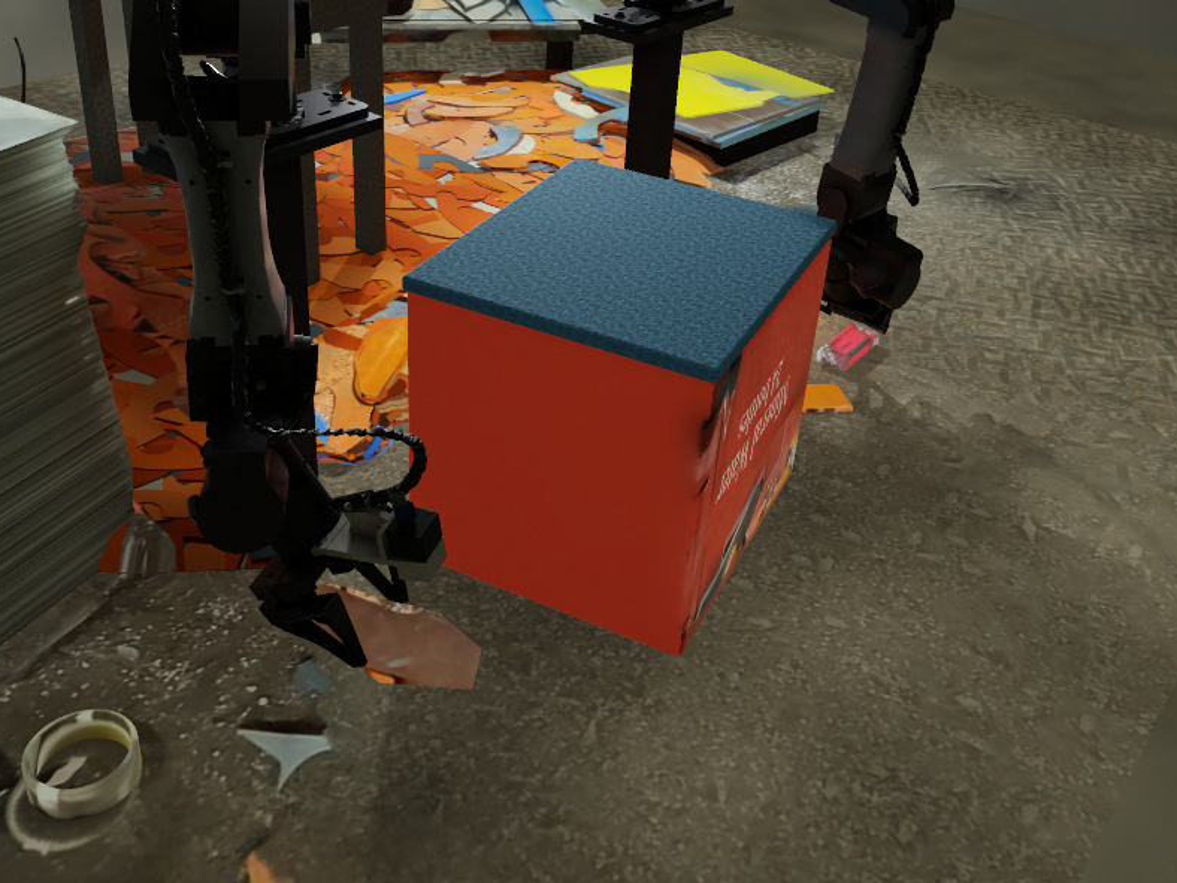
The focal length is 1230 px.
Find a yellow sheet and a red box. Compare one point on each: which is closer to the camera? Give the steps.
Yellow sheet: pixel (732, 72), depth ≈ 245.5 cm
Red box: pixel (572, 402), depth ≈ 107.2 cm
Compare the depths: 107.2 < 245.5
Closer to the camera: red box
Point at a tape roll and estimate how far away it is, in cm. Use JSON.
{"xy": [115, 783], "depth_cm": 96.1}
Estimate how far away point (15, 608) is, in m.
1.111
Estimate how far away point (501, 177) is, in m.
1.981
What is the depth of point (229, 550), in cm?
82.1
